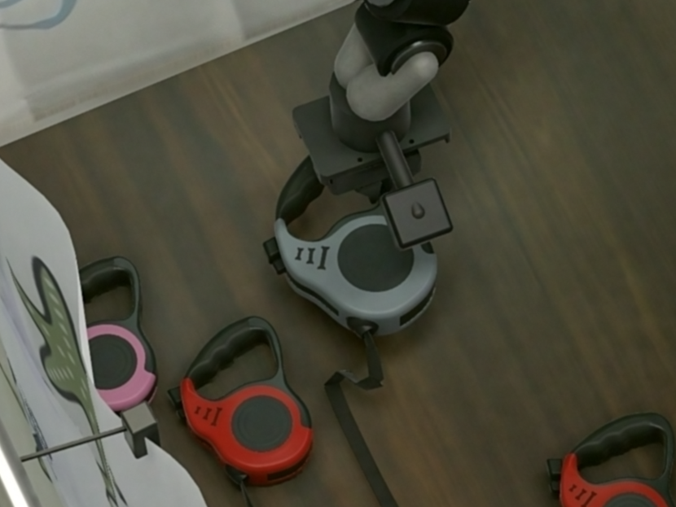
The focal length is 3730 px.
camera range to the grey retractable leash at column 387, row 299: 2.71 meters
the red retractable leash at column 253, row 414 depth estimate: 2.75 meters
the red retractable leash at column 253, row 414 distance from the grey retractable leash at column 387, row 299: 0.14 meters
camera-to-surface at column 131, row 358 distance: 2.77 meters
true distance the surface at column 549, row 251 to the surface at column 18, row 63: 0.43 meters
